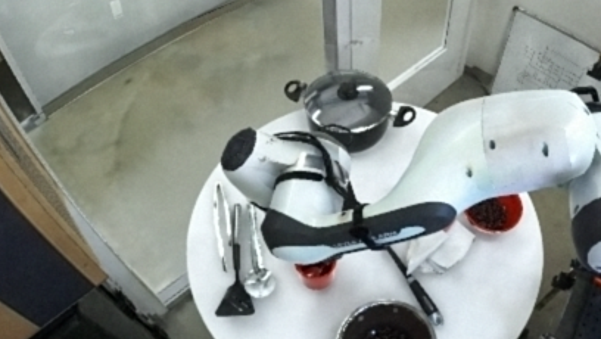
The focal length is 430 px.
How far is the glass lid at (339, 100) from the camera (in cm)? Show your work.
Physical size ~ 24.2 cm
Endpoints: (303, 100), (391, 100)
Apparent size = 391 - 303 = 88 px
Distance = focal length * physical size / apparent size = 430 * 24.2 / 88 = 118.2 cm
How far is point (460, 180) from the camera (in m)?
0.417
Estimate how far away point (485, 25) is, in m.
2.181
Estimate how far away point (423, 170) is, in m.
0.435
